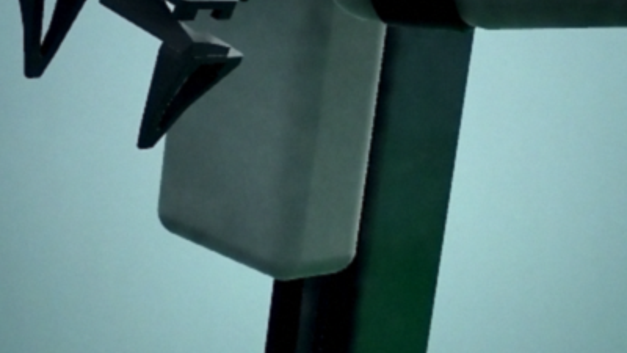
Query: Estimate the distance from the camera to the spot at pixel (271,88). (Unit: m)
Result: 1.5 metres
Query: Estimate the distance from the camera to the spot at pixel (253,35). (Unit: m)
Result: 1.5 metres
Query: Estimate the distance from the camera to the spot at pixel (394,32). (Unit: m)
Result: 1.6 metres
Query: Estimate the distance from the camera to the spot at pixel (278,339). (Unit: m)
Result: 1.7 metres
Query: Estimate the distance from the camera to the spot at pixel (43,46). (Unit: m)
Result: 1.2 metres
